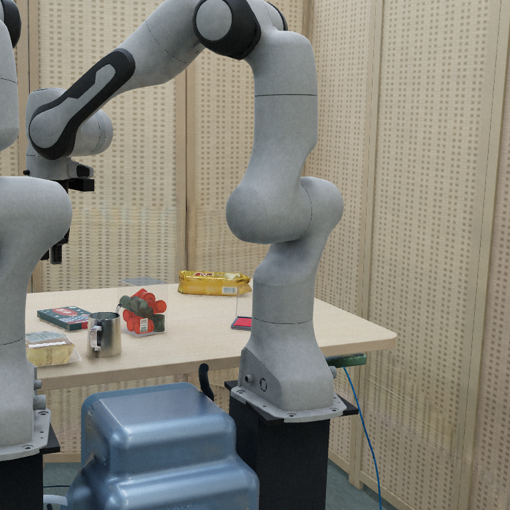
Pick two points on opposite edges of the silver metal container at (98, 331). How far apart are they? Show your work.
True span ~ 6.5 cm
Endpoints: (87, 331), (120, 331)
Span in pixels = 120 - 87 = 33 px
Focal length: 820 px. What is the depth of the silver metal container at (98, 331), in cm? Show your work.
Distance from the camera = focal length * true span / span in pixels = 820 * 6.5 / 33 = 161.5 cm
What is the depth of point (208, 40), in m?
1.346
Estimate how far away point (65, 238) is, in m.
1.642
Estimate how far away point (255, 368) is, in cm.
143.1
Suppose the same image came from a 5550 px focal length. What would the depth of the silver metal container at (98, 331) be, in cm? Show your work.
Distance from the camera = focal length * true span / span in pixels = 5550 * 6.5 / 33 = 1093.2 cm
